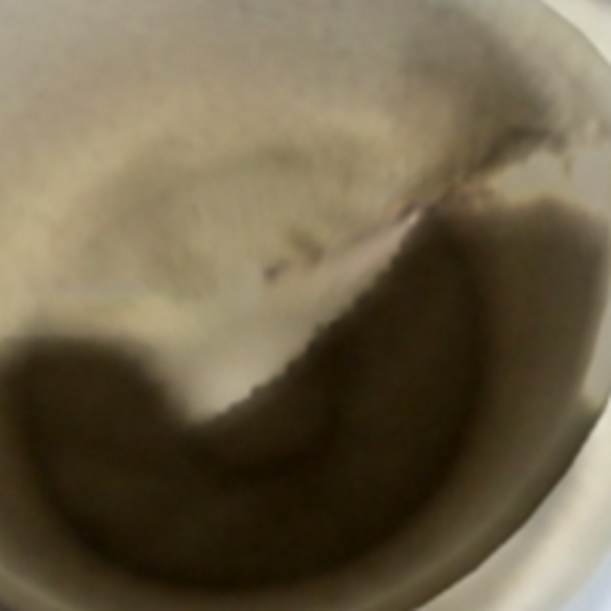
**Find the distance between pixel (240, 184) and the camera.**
Around 94 millimeters.

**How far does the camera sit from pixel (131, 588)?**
Around 91 millimeters.

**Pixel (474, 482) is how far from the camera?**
Around 88 millimeters.

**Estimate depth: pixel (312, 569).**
Around 96 millimeters.

